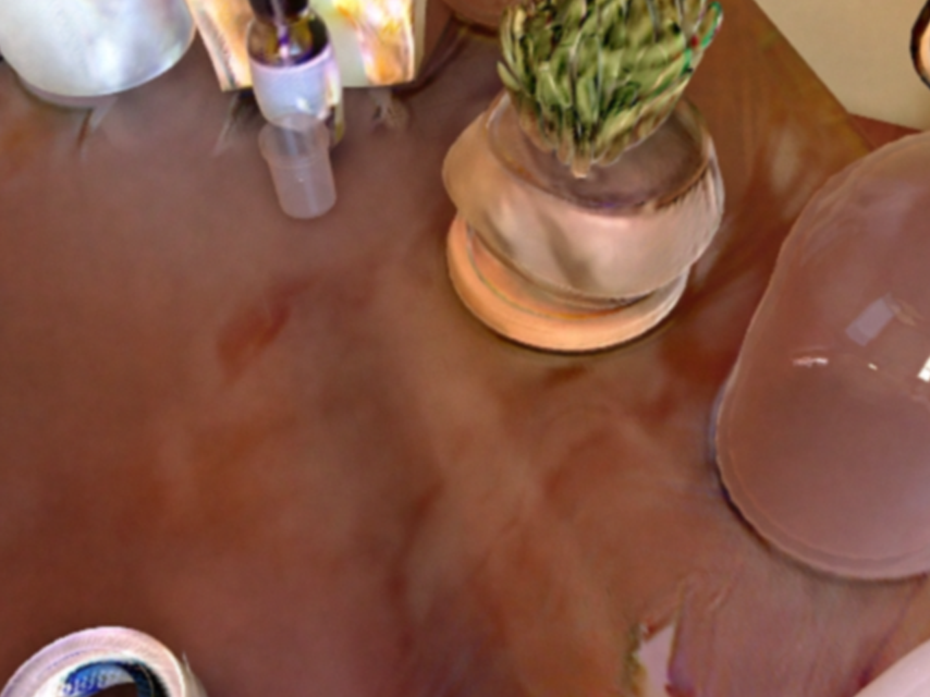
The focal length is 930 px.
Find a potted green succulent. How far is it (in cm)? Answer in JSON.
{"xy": [638, 202], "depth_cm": 26.1}
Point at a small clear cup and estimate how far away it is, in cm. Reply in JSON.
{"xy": [302, 165], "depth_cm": 30.1}
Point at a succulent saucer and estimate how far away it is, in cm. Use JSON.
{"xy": [507, 302], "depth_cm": 29.5}
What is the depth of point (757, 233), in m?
0.316
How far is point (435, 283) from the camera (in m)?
0.307
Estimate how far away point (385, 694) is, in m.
0.235
